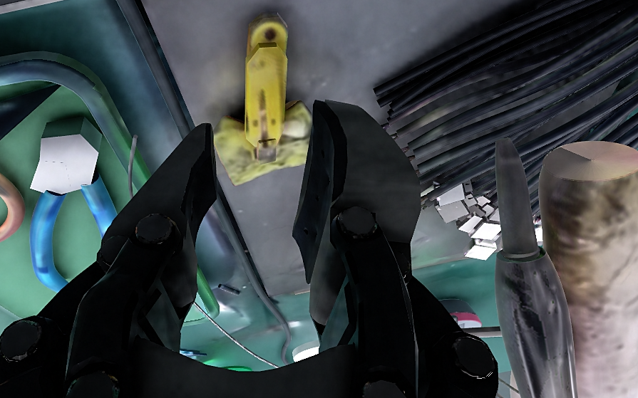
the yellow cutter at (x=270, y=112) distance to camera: 149 mm
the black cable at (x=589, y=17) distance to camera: 159 mm
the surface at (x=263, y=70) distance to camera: 136 mm
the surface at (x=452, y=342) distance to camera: 84 mm
